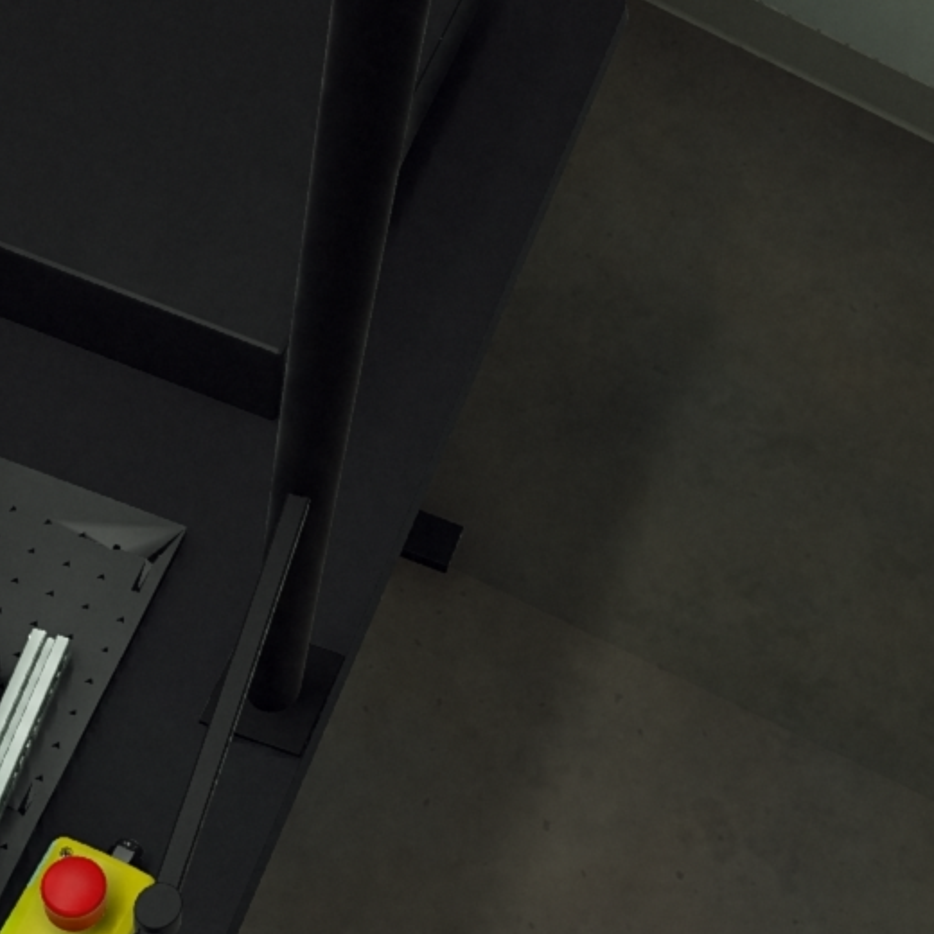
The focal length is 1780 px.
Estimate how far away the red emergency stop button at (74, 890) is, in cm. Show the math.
True size ≈ 4.7 cm
Endpoints: (67, 856), (82, 929)
Size in pixels = √((82 − 67)² + (929 − 856)²) = 75 px
Distance from the camera = focal length × true size / size in pixels = 1780 × 4.7 / 75 = 111.5 cm
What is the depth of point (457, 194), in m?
1.48
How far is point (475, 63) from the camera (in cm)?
155.0
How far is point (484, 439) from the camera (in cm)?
238.4
